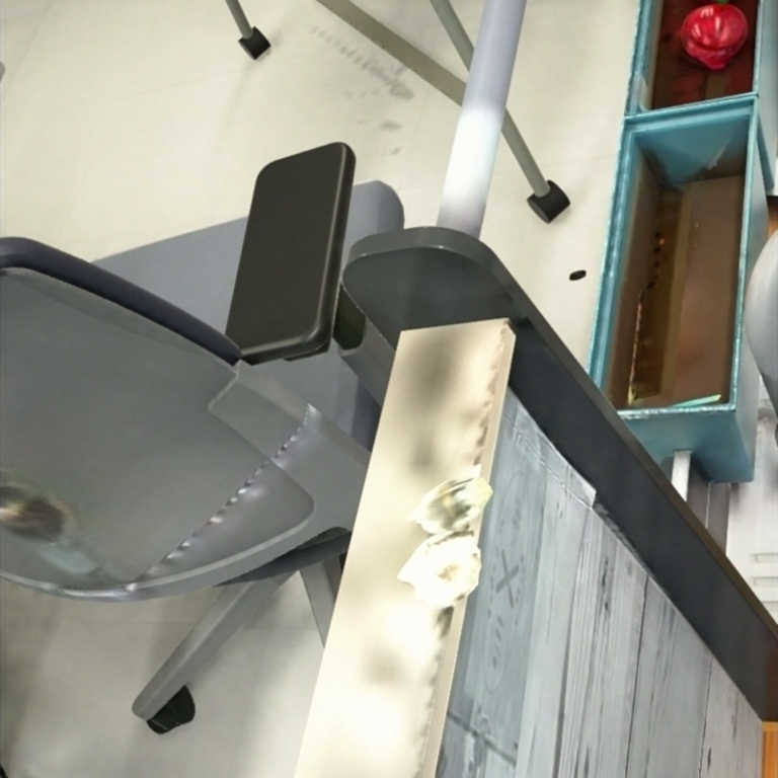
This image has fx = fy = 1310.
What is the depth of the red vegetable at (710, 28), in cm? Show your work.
True span: about 4.6 cm
Endpoints: (691, 11), (737, 52)
Span in pixels = sqrt((737 - 691)^2 + (52 - 11)^2) = 62 px
Distance from the camera = focal length * true span / span in pixels = 1310 * 4.6 / 62 = 97.2 cm
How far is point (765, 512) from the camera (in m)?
0.937
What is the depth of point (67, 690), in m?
1.958
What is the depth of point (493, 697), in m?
0.510
